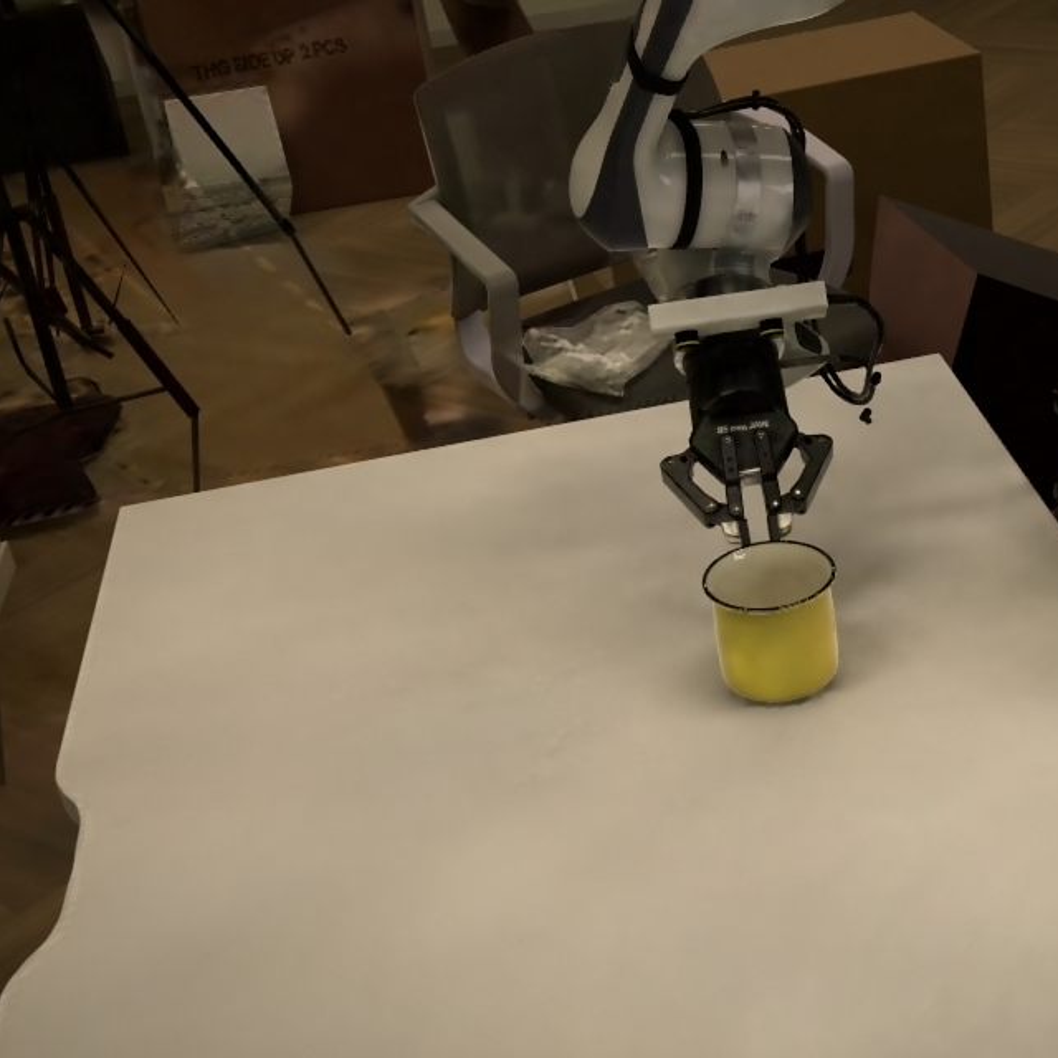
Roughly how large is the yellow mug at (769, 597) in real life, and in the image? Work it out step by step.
Actual span ≈ 12.2 cm
Opposite edges: (768, 540), (772, 702)
Span in pixels = √((772 − 768)² + (702 − 540)²) = 162 px
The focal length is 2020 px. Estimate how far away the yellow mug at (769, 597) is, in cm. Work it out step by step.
Depth = focal length × actual span / span in pixels = 2020 × 12.2 / 162 = 152.1 cm
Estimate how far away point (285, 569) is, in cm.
175.4
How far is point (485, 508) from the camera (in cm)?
180.9
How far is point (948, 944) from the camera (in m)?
1.200
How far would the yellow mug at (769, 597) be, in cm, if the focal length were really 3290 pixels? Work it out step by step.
Depth = focal length × actual span / span in pixels = 3290 × 12.2 / 162 = 247.8 cm
